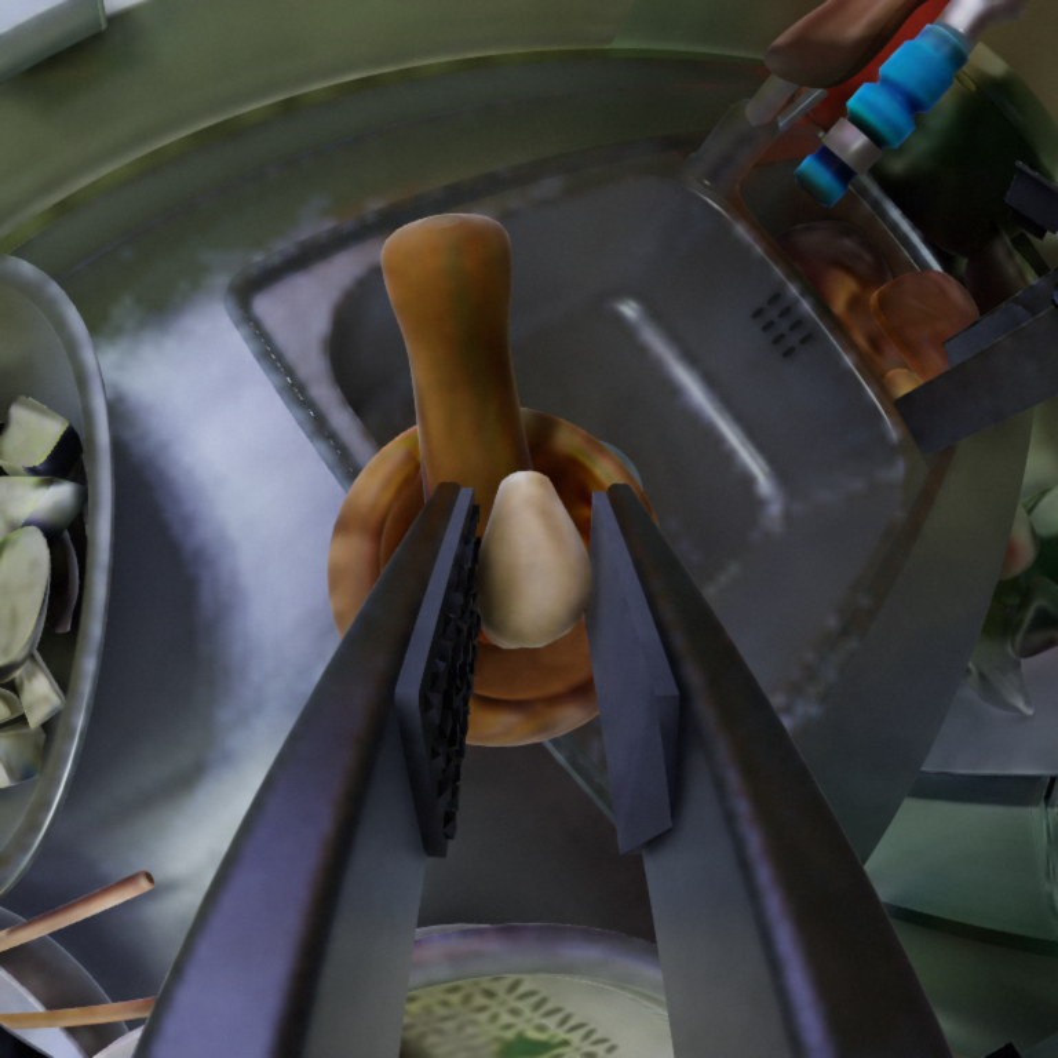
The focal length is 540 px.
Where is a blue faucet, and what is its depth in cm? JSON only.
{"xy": [824, 182], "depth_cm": 18.9}
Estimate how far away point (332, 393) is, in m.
0.24
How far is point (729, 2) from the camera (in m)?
0.32
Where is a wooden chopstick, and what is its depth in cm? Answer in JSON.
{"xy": [141, 1003], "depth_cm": 8.8}
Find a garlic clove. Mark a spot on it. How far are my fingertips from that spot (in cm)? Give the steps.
Where the fingertips would meet: at (533, 556), depth ~ 9.1 cm
Garlic clove: at (514, 564), depth ~ 7.7 cm
Forward = object depth - fingertip depth = 7.7 - 9.1 = -1.4 cm
Right of the fingertips ~ -0.3 cm
Down from the fingertips ~ 0.0 cm
Straight-line distance = sqrt(forward**2 + right**2 + down**2) = sqrt((-1.4)**2 + (-0.3)**2 + 0.0**2) = 1.4 cm
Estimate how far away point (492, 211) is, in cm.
29.3
